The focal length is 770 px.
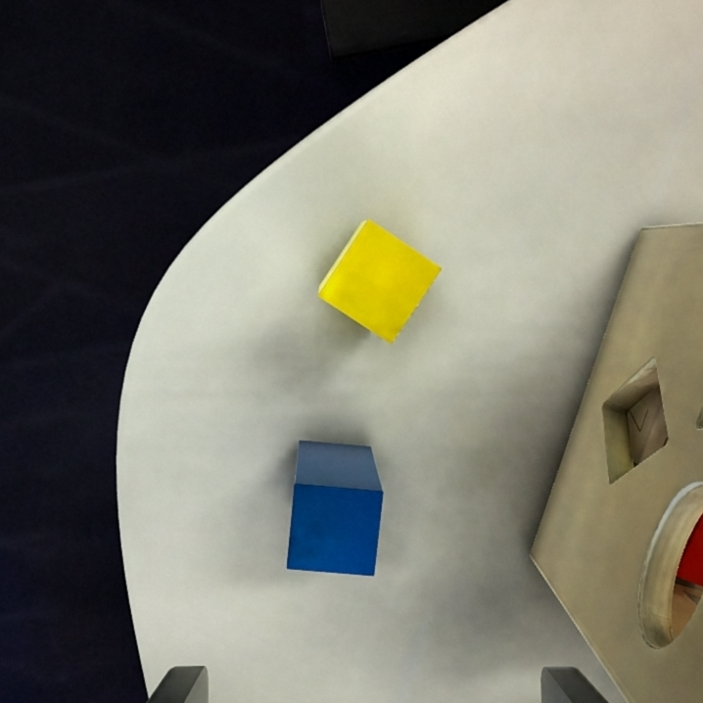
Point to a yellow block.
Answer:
(366, 291)

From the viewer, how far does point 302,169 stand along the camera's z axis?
0.293 meters

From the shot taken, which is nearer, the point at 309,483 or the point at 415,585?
the point at 309,483

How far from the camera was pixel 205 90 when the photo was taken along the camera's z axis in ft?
3.308

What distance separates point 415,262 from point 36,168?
915mm

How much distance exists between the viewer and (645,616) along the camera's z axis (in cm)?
22.1

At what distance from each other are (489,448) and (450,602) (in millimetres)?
67

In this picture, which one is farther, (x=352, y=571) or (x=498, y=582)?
(x=498, y=582)

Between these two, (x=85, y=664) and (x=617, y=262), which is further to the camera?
(x=85, y=664)

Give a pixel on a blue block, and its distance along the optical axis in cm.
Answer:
[335,535], 25.1 cm

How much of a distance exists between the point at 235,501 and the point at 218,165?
2.579 ft

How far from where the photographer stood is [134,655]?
1107mm

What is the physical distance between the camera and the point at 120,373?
105.3 cm

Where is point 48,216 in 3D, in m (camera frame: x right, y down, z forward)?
(-0.403, -0.179, 1.022)

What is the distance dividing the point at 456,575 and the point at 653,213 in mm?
164

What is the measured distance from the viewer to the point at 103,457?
3.502 feet

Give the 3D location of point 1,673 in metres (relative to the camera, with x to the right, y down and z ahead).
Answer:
(-0.503, 0.463, 1.103)

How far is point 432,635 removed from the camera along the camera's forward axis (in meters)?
0.320

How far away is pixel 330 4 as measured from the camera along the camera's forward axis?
925 millimetres
